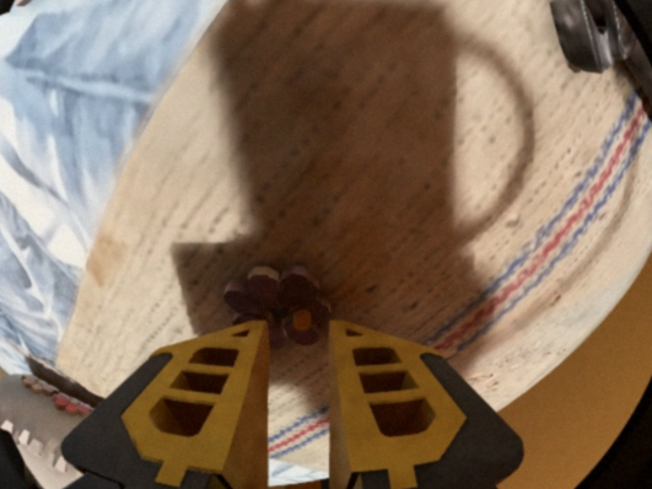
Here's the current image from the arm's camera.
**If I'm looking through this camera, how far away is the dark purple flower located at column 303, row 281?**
Estimated at 9.4 centimeters.

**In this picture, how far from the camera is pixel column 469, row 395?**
4.7 centimeters, roughly.

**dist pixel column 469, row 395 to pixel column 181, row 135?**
I get 9.3 centimeters.

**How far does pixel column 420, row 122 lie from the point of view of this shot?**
It's about 7.5 centimeters away.

